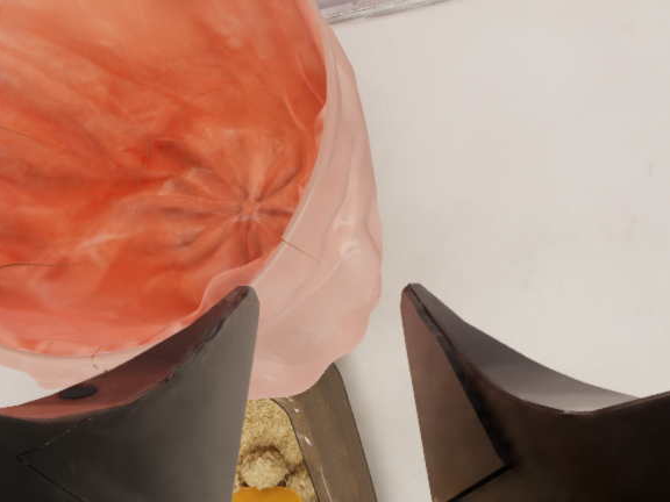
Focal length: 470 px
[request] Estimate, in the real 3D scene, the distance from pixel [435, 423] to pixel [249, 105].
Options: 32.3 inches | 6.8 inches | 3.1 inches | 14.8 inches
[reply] 14.8 inches
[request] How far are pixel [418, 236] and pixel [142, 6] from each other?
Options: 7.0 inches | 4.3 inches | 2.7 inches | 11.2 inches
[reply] 11.2 inches
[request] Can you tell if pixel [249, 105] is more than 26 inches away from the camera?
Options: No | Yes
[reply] No
